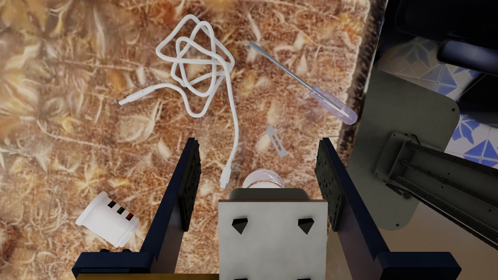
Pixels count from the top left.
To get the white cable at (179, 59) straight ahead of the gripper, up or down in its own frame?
up
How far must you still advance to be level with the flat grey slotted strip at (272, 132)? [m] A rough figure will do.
0.15
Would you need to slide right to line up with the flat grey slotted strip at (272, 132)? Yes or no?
Yes.
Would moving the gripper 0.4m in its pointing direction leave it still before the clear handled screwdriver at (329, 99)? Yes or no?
No.
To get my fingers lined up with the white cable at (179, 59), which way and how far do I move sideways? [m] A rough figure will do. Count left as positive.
0.08
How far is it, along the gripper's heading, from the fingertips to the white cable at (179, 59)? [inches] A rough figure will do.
5
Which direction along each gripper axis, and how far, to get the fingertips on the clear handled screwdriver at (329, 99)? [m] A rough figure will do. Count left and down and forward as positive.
-0.08, 0.03, 0.15
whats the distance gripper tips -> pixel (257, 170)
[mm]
171
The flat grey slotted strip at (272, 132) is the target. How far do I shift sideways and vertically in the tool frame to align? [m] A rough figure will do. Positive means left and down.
-0.02, 0.07
